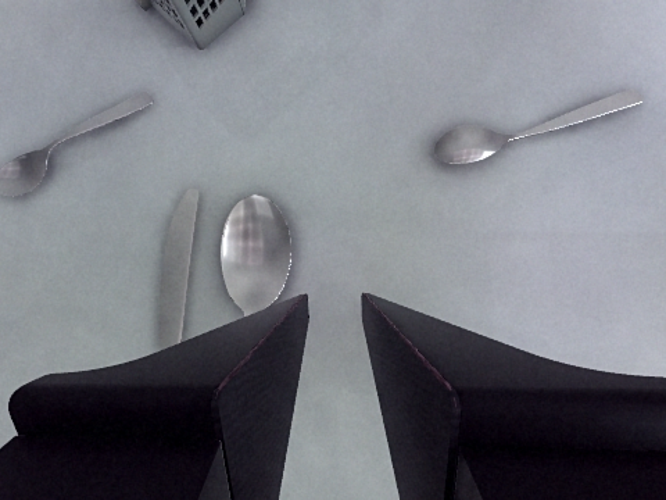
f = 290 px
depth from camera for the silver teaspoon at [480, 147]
0.182 meters
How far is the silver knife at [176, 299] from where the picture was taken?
0.178 meters
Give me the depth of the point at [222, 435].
0.038 meters
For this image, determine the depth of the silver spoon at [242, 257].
0.182 meters
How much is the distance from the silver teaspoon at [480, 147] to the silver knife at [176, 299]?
0.208 meters
